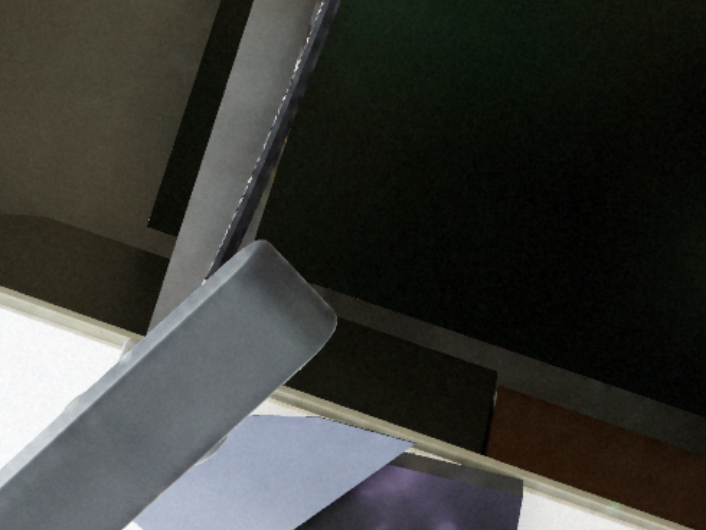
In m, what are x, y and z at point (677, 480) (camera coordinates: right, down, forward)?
(0.311, 0.206, 1.253)

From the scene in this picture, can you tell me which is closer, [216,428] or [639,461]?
[216,428]

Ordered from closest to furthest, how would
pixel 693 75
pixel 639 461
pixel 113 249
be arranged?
pixel 639 461 < pixel 113 249 < pixel 693 75

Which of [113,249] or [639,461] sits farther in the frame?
[113,249]

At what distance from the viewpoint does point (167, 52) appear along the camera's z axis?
1.74 metres

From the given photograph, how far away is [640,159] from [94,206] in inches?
28.21

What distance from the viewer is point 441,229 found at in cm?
168.5

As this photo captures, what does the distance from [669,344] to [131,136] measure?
749 millimetres

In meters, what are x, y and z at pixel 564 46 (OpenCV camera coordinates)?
(0.269, -0.278, 1.664)

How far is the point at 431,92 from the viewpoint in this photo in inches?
66.36

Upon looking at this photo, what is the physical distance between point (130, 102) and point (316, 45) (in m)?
1.33

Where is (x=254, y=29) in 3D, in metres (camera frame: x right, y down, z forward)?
(-0.035, -0.085, 0.472)

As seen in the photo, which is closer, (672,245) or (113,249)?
(113,249)

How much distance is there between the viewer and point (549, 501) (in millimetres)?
819

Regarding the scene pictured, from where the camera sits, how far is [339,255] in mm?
1702

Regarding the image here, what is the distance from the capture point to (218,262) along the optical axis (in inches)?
16.49

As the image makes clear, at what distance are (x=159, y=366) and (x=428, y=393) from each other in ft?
2.62

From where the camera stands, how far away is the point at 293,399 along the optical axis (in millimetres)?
852

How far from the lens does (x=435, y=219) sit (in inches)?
66.38

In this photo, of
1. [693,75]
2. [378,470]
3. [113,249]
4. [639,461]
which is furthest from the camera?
[693,75]

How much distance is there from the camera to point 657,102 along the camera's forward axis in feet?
5.41

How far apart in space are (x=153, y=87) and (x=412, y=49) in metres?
0.35

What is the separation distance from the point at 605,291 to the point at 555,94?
259 millimetres
